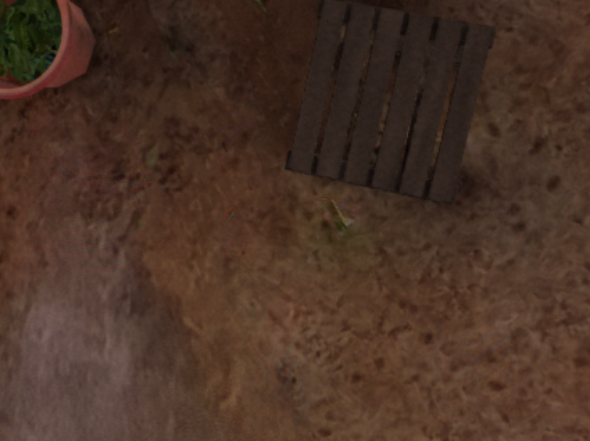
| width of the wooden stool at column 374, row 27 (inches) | 9 |
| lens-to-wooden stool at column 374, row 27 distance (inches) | 39 |
